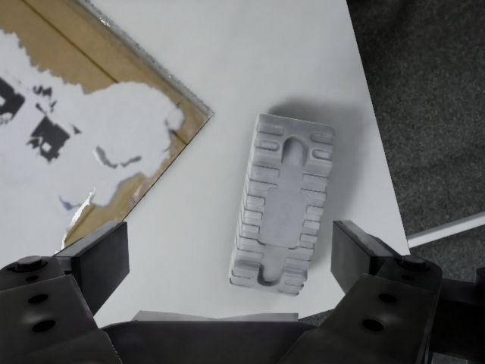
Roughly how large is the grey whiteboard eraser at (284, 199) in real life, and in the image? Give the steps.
Real span ≈ 13.1 cm
Edge pixels: (268, 292), (298, 119)
Apparent span = √((298 − 268)² + (292 − 119)²) = 176 px
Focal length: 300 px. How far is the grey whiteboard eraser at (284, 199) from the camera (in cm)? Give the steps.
Distance from the camera = focal length × real span / apparent span = 300 × 13.1 / 176 = 22.3 cm
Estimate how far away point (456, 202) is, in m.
1.019
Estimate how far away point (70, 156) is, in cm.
25.3
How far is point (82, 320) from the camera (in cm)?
4.6
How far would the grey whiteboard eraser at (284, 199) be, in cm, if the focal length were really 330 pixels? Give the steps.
Distance from the camera = focal length × real span / apparent span = 330 × 13.1 / 176 = 24.6 cm
